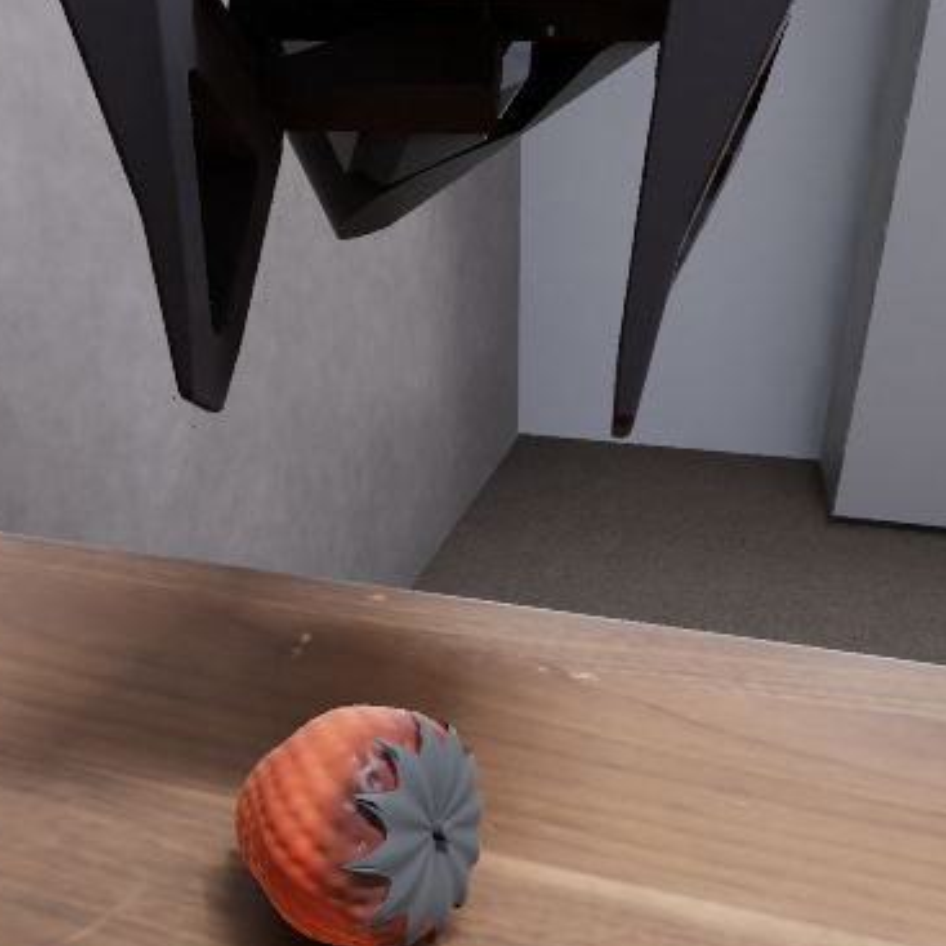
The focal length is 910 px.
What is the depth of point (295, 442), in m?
1.445
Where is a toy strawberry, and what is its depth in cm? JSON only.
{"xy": [403, 795], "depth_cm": 16.0}
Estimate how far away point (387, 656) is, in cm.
27.0
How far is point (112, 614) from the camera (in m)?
0.293
